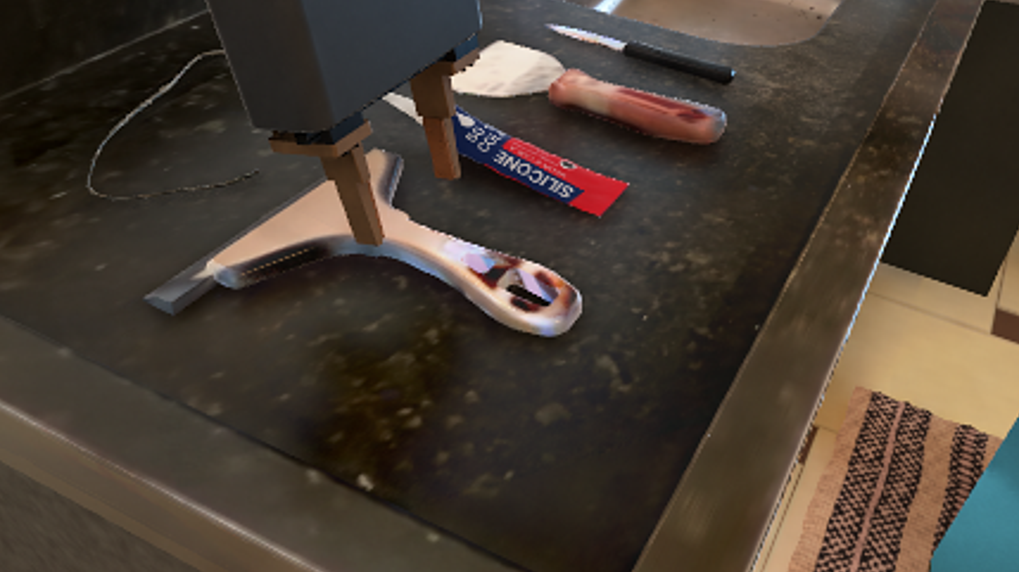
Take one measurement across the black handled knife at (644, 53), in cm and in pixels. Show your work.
Actual size ≈ 16.1 cm
Opposite edges: (546, 26), (733, 78)
Size in pixels = √((733 - 546)² + (78 - 26)²) = 194 px
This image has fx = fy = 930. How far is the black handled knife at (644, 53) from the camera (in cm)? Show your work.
Distance from the camera = focal length × actual size / size in pixels = 930 × 16.1 / 194 = 77.2 cm
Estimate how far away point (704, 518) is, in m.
0.355
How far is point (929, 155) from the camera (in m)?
1.941
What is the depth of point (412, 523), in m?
0.342
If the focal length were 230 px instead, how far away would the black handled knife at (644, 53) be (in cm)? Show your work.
Distance from the camera = focal length × actual size / size in pixels = 230 × 16.1 / 194 = 19.1 cm
